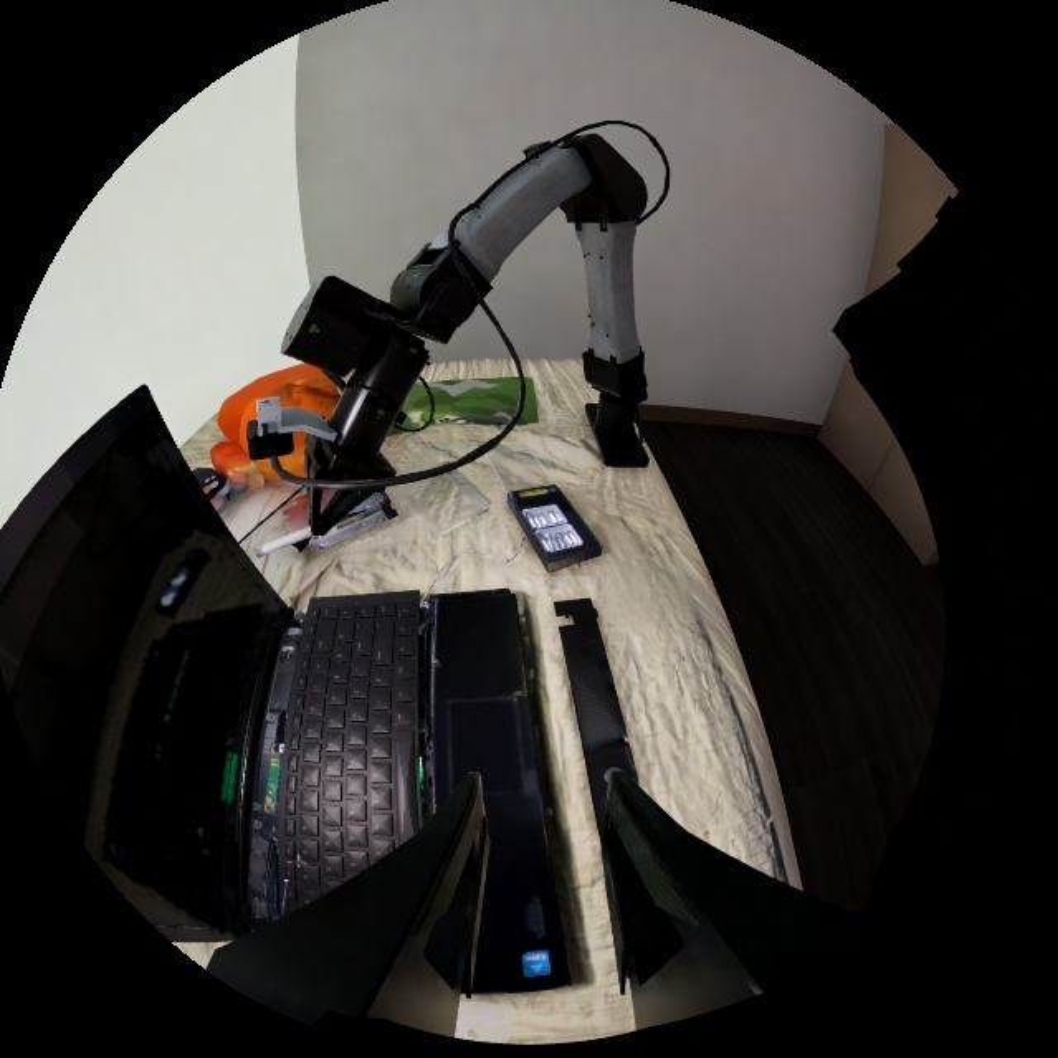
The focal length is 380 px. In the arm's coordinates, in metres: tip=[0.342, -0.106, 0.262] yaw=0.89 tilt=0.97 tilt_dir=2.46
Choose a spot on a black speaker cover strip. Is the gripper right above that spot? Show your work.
Black speaker cover strip: pixel (592, 681)
Spot straight below the gripper: (532, 817)
Offset right in the picture ≈ 0.051 m
Offset up in the picture ≈ 0.115 m
Picture right, in the arm's axes = (cos(yaw), sin(yaw)) = (cos(0.89), sin(0.89)) = (0.629, 0.777)
Picture up, in the arm's axes = (-sin(yaw), cos(yaw)) = (-0.777, 0.629)
Move = offset right × picture right + offset up × picture up = 0.051 × (0.629, 0.777) + 0.115 × (-0.777, 0.629) = (-0.057, 0.112) m
Goal = tip + move = (0.342, -0.106) + (-0.057, 0.112) = (0.285, 0.006) m
Distance to move = √((-0.057)² + 0.112²) = 0.126 m
Lined up (within 0.02 m)? 0.126 ≥ 0.02, so no
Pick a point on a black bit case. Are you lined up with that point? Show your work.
Black bit case: pixel (561, 538)
Spot straight below the gripper: (532, 817)
Offset right in the picture ≈ 0.031 m
Offset up in the picture ≈ 0.272 m
Picture right, in the arm's axes = (cos(yaw), sin(yaw)) = (cos(0.89), sin(0.89)) = (0.629, 0.777)
Picture up, in the arm's axes = (-sin(yaw), cos(yaw)) = (-0.777, 0.629)
Move = offset right × picture right + offset up × picture up = 0.031 × (0.629, 0.777) + 0.272 × (-0.777, 0.629) = (-0.192, 0.195) m
Goal = tip + move = (0.342, -0.106) + (-0.192, 0.195) = (0.150, 0.089) m
Distance to move = √((-0.192)² + 0.195²) = 0.274 m
Lined up (within 0.02 m)? 0.274 ≥ 0.02, so no
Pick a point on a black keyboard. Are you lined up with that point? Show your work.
Black keyboard: pixel (359, 718)
Spot straight below the gripper: (532, 817)
Offset right in the picture ≈ -0.137 m
Offset up in the picture ≈ 0.066 m
Picture right, in the arm's axes = (cos(yaw), sin(yaw)) = (cos(0.89), sin(0.89)) = (0.629, 0.777)
Picture up, in the arm's axes = (-sin(yaw), cos(yaw)) = (-0.777, 0.629)
Move = offset right × picture right + offset up × picture up = -0.137 × (0.629, 0.777) + 0.066 × (-0.777, 0.629) = (-0.137, -0.065) m
Goal = tip + move = (0.342, -0.106) + (-0.137, -0.065) = (0.205, -0.171) m
Distance to move = √((-0.137)² + (-0.065)²) = 0.152 m
Lined up (within 0.02 m)? 0.152 ≥ 0.02, so no
